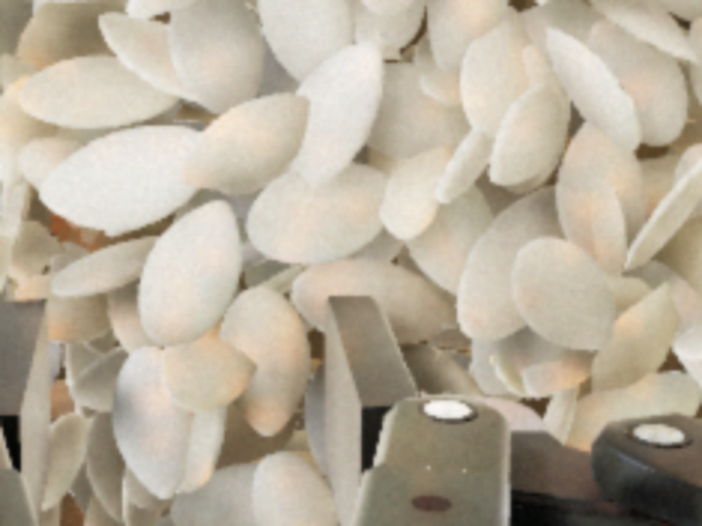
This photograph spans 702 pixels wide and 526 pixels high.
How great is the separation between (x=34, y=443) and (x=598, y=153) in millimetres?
74

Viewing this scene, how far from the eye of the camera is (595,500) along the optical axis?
0.512 feet

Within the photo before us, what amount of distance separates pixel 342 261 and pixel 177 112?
0.094 feet

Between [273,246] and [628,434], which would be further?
[273,246]

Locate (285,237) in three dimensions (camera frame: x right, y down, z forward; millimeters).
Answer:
(-8, -3, 202)

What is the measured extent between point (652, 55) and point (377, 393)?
0.058 m

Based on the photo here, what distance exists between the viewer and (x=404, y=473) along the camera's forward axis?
13.7cm

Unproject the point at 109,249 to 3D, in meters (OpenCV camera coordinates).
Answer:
(-0.031, -0.002, 0.213)

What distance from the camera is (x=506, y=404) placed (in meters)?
0.178

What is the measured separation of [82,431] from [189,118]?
0.043 m

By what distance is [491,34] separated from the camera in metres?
0.200

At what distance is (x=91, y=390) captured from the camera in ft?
0.688

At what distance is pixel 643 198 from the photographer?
0.204 metres

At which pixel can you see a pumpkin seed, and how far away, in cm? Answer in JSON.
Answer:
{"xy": [231, 150], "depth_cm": 19.8}

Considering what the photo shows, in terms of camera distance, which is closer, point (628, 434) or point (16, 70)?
point (628, 434)

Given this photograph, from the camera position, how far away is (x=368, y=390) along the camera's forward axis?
0.173 meters

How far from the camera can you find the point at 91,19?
0.212 meters
